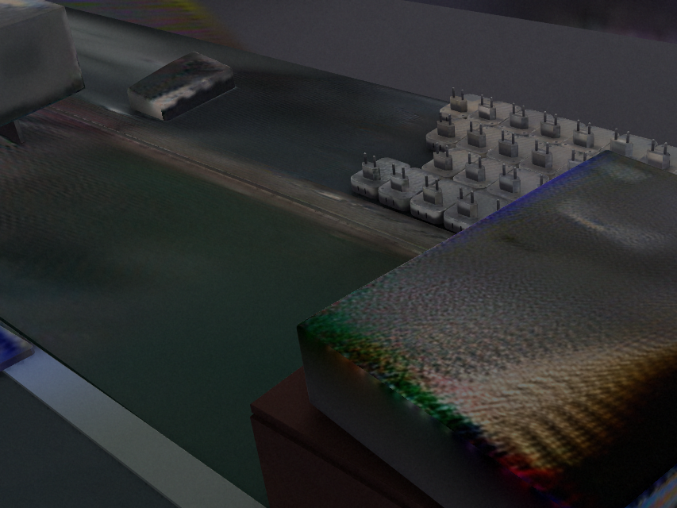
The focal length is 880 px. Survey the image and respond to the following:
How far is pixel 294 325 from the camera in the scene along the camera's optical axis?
1.09 metres

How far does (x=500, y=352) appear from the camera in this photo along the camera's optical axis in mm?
653

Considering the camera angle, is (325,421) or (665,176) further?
(665,176)

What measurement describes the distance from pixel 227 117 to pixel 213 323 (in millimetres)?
618

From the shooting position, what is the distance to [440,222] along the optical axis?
1233 millimetres

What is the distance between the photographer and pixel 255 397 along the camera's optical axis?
99.1 centimetres

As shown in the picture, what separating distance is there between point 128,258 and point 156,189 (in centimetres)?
20.0

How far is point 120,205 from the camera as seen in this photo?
1.40 m

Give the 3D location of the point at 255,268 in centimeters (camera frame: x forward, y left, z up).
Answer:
(120.7, 11.4, -2.0)

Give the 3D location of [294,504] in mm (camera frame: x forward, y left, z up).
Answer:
(797, 40, -226)

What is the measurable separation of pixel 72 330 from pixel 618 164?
69.8 cm

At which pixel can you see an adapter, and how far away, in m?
(488, 135), 1.396 m

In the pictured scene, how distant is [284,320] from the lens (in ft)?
3.62

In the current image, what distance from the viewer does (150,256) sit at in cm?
126.5

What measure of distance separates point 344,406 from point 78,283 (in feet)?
2.12

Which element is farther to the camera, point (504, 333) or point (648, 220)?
point (648, 220)

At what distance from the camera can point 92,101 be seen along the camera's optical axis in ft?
5.82

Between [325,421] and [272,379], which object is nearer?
[325,421]
